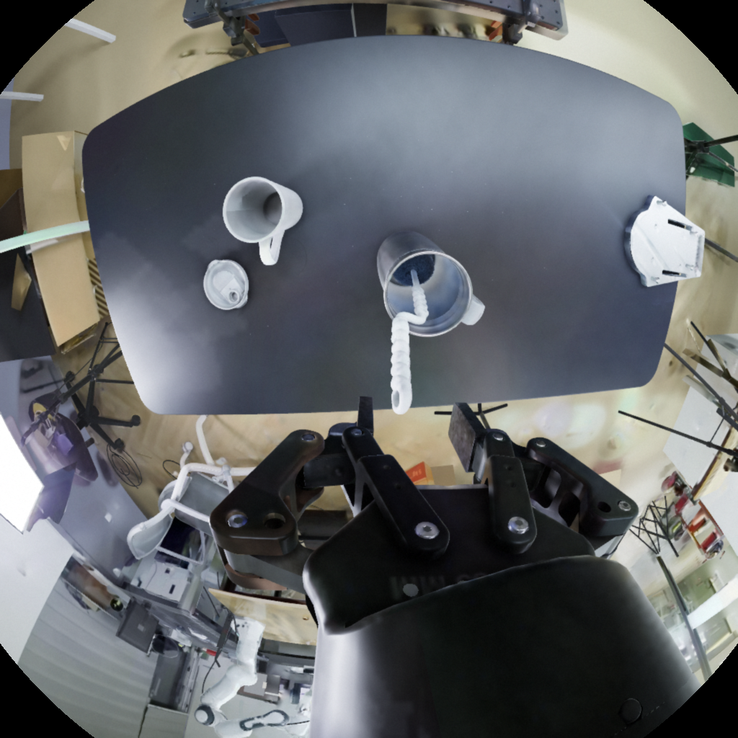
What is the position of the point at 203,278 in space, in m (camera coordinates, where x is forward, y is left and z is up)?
(0.504, 0.299, 0.164)

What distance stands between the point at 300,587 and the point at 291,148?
53.3cm

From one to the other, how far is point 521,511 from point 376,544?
4.1cm

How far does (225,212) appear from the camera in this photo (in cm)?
34.2

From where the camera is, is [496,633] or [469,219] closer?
[496,633]

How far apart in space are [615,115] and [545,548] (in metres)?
0.71

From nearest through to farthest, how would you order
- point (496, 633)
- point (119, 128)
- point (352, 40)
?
point (496, 633) → point (352, 40) → point (119, 128)

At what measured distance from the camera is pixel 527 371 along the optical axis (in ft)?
1.90

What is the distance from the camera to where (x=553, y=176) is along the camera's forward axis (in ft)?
1.32

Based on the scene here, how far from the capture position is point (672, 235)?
1.297 feet

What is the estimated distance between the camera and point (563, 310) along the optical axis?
0.52m

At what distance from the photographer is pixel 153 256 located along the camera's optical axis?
0.48 metres

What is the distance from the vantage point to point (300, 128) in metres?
0.39

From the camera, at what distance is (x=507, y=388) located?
597 millimetres

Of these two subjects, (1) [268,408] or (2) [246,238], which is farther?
(1) [268,408]

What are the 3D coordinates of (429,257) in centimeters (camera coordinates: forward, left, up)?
(41.0, -8.2, 15.2)

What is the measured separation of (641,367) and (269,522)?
84.1 centimetres

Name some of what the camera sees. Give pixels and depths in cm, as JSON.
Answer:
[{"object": "bottle brush", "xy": [400, 349], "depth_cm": 25.0}, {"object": "white mug", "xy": [267, 212], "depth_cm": 45.0}, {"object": "cup lid", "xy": [230, 293], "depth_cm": 50.5}]
